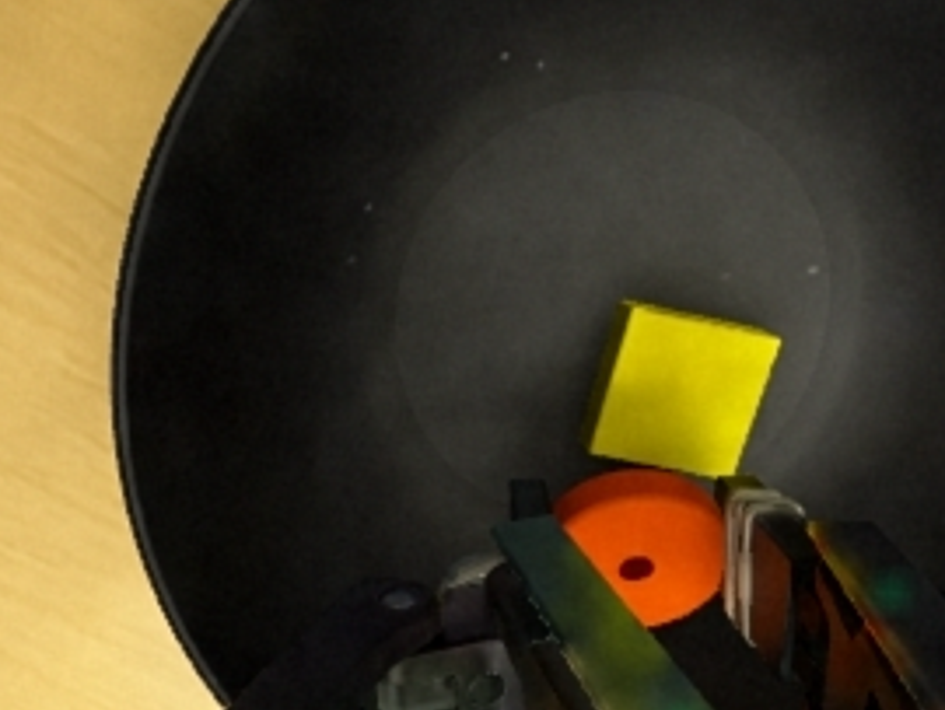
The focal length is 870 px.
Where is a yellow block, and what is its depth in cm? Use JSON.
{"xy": [701, 410], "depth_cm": 17.6}
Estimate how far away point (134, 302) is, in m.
0.111
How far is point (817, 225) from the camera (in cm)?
17.5
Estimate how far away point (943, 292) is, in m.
0.172
